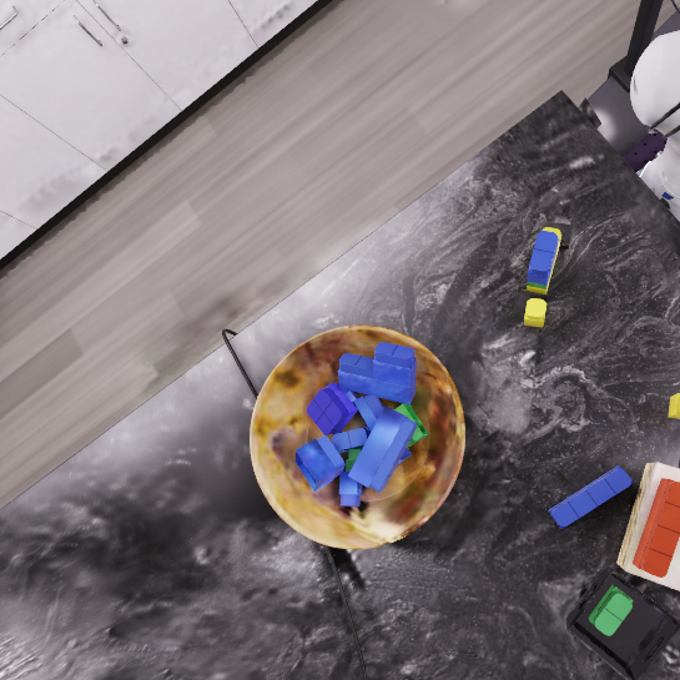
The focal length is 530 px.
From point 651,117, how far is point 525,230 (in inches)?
10.62

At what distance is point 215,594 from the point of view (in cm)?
92.3

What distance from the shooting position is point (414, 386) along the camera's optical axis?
33.78 inches

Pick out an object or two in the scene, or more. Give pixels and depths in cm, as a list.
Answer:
- blue long toy brick (580, 503): 72.7 cm

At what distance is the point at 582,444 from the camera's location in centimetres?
77.8

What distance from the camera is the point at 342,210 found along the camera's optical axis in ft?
7.00

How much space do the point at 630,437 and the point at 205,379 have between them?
74.8 centimetres

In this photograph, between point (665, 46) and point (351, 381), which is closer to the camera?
point (665, 46)

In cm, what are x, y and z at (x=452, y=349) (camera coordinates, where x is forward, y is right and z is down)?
(88.4, 19.7, 2.3)

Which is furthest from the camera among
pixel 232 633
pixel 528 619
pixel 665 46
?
pixel 232 633

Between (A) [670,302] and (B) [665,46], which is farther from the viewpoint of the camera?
(A) [670,302]

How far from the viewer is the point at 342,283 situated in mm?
980

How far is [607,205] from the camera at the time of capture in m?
0.85

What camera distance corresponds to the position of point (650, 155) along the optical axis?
1.02 metres

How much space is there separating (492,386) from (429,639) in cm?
41.7

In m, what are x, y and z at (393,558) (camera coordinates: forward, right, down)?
(0.834, 0.093, 0.364)

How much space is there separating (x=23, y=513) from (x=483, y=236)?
103.2 centimetres

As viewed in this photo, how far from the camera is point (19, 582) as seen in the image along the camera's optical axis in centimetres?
106.3
